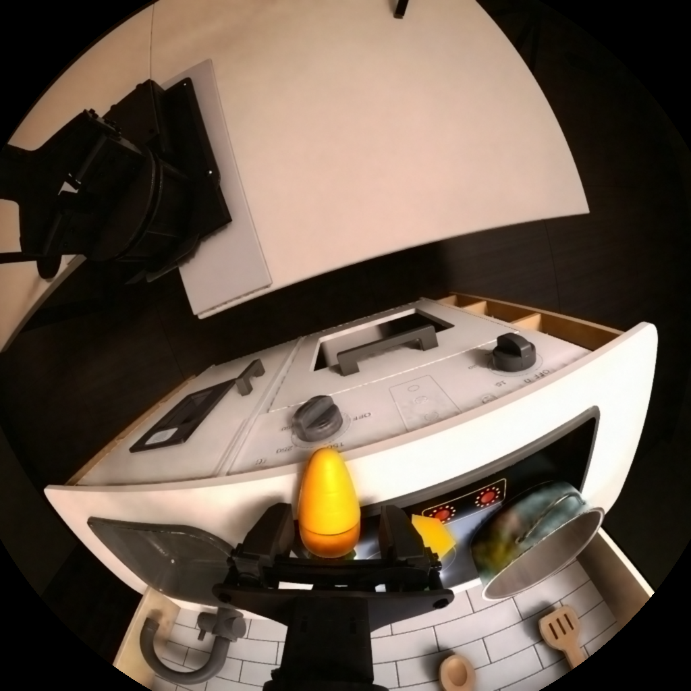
The z-distance from the camera to the faucet near (224, 623) is 19.2 centimetres.
When the oven door near (333, 360) and the metal pot near (555, 530) are compared by distance to the camera, the closer is the metal pot.
From the camera's viewpoint, the farther of the oven knob near (307, 420) and pixel (505, 223) is pixel (505, 223).
From the metal pot near (555, 530) to pixel (505, 223) it is 28.0 centimetres.
Of pixel (134, 558) and the carrot near (319, 507), the one nearer the lens is the carrot near (319, 507).
